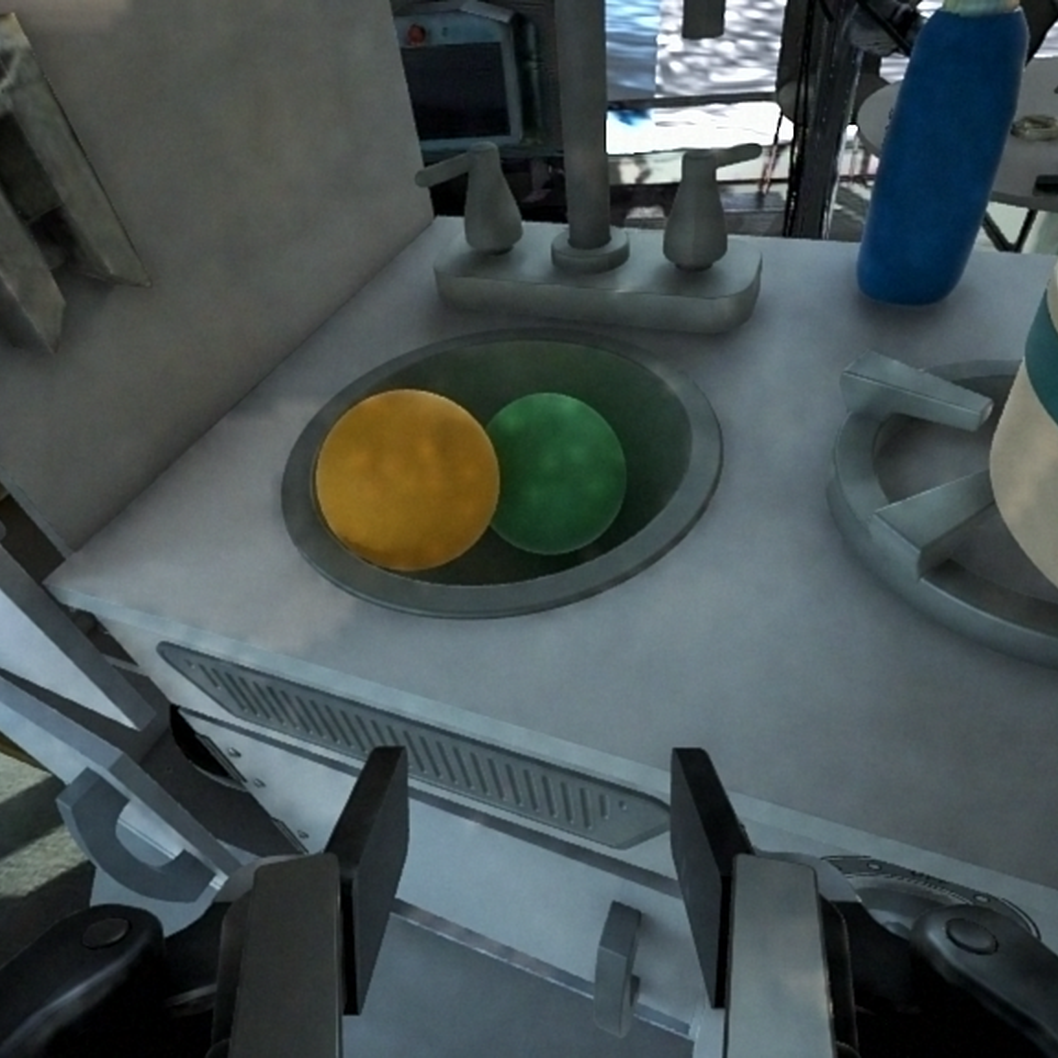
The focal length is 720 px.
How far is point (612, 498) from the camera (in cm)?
28.5
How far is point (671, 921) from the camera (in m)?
0.264
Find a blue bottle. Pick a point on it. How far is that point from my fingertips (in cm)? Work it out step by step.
Where the fingertips would meet: pixel (538, 786), depth: about 13.8 cm
Blue bottle: pixel (961, 67), depth: about 25.6 cm
Forward = object depth - fingertip depth = 25.6 - 13.8 = 11.8 cm
Right of the fingertips: about 14.9 cm
Down from the fingertips: about -21.3 cm
Total distance = sqrt(forward^2 + right^2 + down^2) = sqrt(11.8^2 + 14.9^2 + (-21.3)^2) = 28.5 cm
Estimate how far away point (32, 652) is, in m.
0.288
